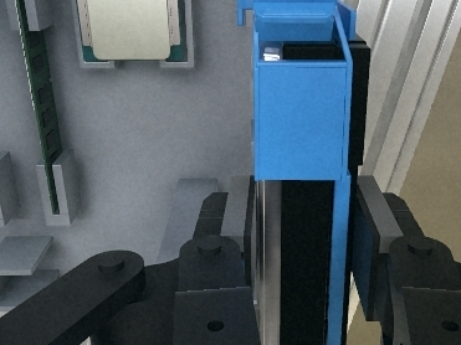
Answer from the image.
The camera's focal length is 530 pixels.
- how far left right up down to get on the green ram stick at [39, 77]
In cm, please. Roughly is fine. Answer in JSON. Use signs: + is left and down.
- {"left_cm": 13, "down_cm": -1}
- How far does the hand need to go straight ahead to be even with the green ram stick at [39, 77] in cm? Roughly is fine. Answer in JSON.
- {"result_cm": 15}
